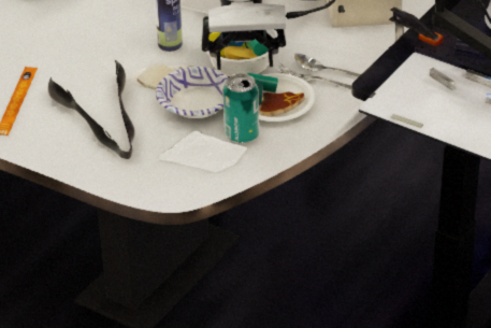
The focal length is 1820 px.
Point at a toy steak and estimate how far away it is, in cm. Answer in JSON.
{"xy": [277, 104], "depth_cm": 342.7}
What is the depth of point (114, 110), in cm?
346.0
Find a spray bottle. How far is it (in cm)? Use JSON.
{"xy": [173, 15], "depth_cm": 354.8}
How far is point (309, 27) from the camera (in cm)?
365.1
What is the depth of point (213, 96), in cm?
347.7
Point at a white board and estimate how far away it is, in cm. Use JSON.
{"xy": [472, 122], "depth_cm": 315.0}
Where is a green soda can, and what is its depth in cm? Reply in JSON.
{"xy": [235, 100], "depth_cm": 329.6}
